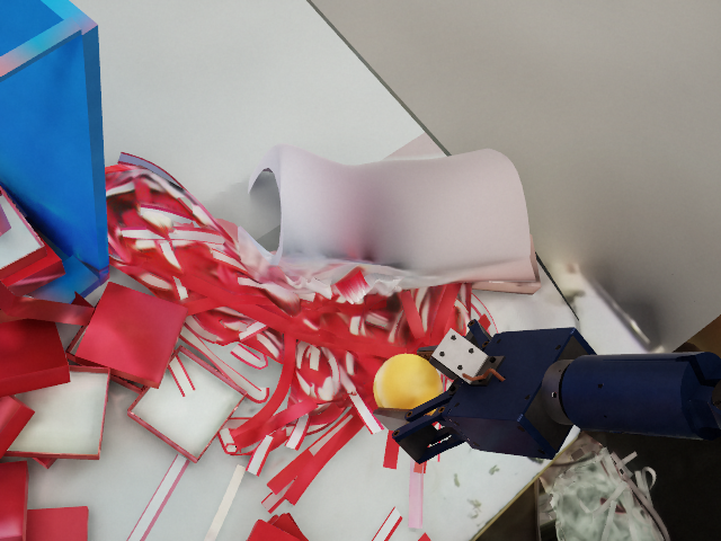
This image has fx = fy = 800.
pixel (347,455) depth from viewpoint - 883 millimeters
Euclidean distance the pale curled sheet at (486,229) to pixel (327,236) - 235 millimeters
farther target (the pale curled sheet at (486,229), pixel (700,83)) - pixel (700,83)
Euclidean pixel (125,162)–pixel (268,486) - 410 millimeters
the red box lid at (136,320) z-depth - 840 millimeters
